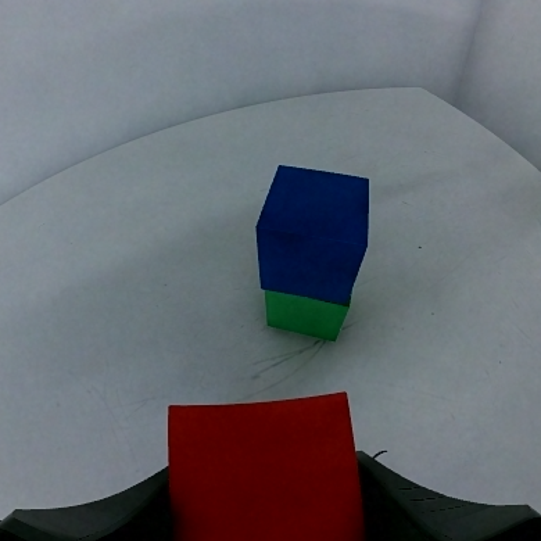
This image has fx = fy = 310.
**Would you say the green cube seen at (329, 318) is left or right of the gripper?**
right

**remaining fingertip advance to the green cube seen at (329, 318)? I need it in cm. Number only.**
9.1

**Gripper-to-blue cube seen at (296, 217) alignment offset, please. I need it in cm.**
right 1.1, up 9.9

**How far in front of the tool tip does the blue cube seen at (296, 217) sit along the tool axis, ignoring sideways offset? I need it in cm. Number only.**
4.3

